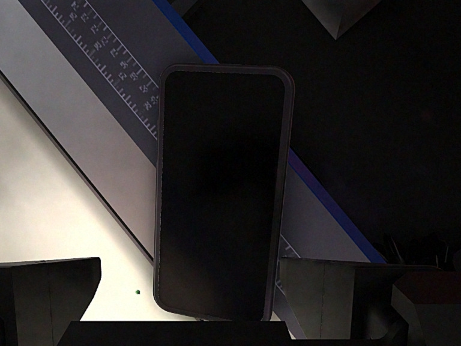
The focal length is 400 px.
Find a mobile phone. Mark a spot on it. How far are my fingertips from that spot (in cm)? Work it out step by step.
Where the fingertips would meet: pixel (190, 265), depth ≈ 18.8 cm
Mobile phone: pixel (213, 229), depth ≈ 24.7 cm
Ahead = object depth - fingertip depth = 24.7 - 18.8 = 5.9 cm
Right of the fingertips ≈ 1.3 cm
Down from the fingertips ≈ -0.8 cm
Total distance = √(ahead² + right² + down²) = √(5.9² + 1.3² + (-0.8)²) = 6.1 cm
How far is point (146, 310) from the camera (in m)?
0.287
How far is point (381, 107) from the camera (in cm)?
90.0
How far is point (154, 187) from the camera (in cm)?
26.7
